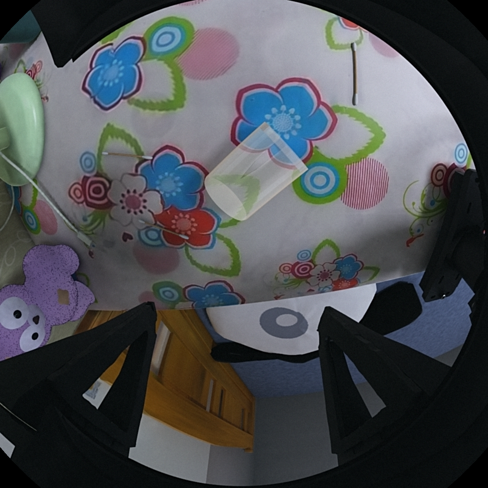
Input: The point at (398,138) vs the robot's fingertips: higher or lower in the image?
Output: higher
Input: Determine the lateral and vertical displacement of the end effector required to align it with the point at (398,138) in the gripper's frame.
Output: 165 mm to the right, 98 mm up
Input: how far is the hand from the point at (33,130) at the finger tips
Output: ~322 mm
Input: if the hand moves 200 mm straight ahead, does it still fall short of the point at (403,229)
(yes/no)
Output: no
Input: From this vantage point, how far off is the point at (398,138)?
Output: ~170 mm
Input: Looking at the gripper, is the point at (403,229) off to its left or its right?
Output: right
